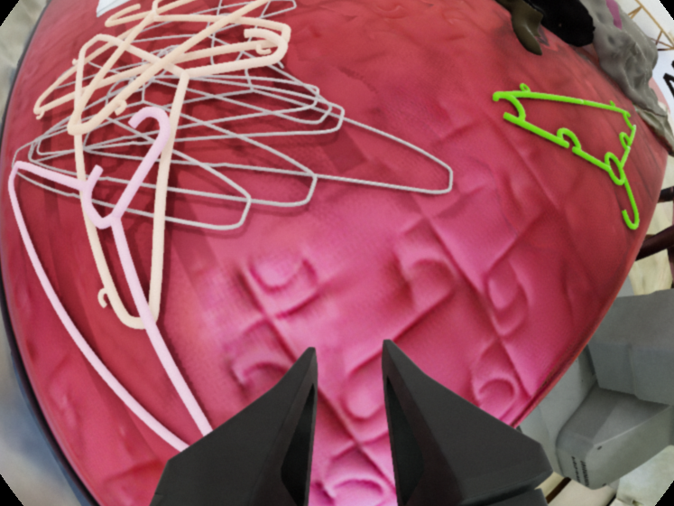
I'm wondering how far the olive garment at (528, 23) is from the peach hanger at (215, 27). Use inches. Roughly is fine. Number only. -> 20
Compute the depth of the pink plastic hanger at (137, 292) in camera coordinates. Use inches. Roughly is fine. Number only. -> 6
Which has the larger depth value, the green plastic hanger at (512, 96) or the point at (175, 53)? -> green plastic hanger at (512, 96)
